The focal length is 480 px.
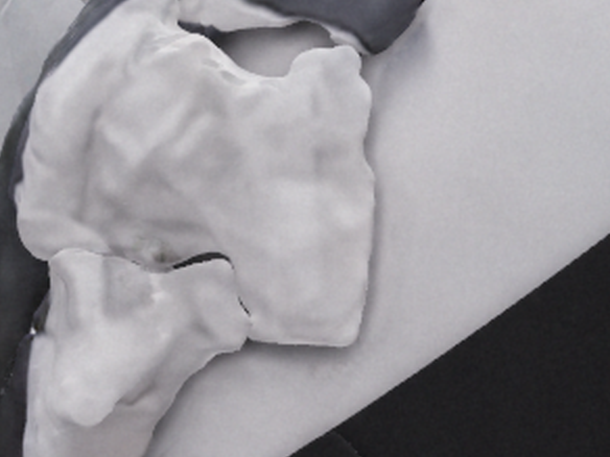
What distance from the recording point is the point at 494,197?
21.5 centimetres

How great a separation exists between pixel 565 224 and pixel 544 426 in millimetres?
92

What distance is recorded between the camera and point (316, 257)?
0.233 meters

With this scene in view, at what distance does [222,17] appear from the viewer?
303 millimetres

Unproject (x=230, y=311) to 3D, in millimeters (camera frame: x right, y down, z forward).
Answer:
(-39, 42, 246)

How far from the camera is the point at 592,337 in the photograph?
0.571 ft

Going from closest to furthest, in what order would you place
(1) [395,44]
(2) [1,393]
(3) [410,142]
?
(3) [410,142]
(1) [395,44]
(2) [1,393]

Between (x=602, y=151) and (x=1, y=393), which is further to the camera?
(x=1, y=393)

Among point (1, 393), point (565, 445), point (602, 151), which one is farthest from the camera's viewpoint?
point (1, 393)

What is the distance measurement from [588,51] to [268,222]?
0.191 m

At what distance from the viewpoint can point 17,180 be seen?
0.883 feet

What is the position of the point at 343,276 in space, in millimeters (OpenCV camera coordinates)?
(18, 22, 222)

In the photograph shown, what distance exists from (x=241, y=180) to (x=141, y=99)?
79 mm

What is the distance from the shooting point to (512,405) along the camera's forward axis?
181 millimetres

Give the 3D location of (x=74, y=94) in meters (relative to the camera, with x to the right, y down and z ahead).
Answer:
(-0.137, -0.085, 0.261)

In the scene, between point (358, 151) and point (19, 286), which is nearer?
point (358, 151)

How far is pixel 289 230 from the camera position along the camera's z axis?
0.792 ft

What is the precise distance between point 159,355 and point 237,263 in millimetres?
63

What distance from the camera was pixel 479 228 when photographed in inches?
8.42

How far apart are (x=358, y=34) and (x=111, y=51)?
14.9 centimetres

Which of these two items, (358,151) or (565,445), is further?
(358,151)

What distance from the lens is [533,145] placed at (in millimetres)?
213

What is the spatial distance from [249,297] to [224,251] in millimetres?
31
